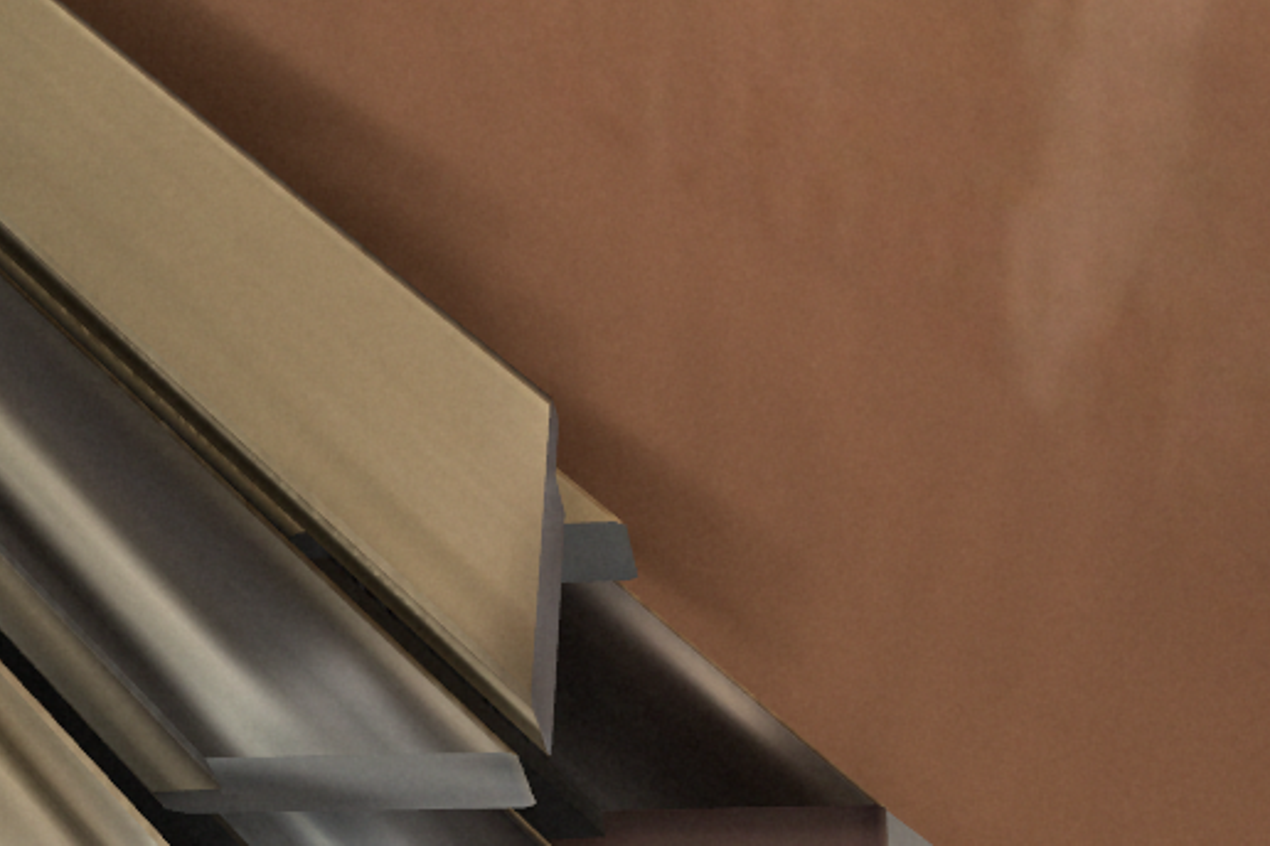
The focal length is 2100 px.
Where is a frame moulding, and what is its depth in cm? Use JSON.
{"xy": [397, 502], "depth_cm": 22.4}
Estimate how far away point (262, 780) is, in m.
0.213
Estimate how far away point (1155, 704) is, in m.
0.224
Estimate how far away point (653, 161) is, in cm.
22.8
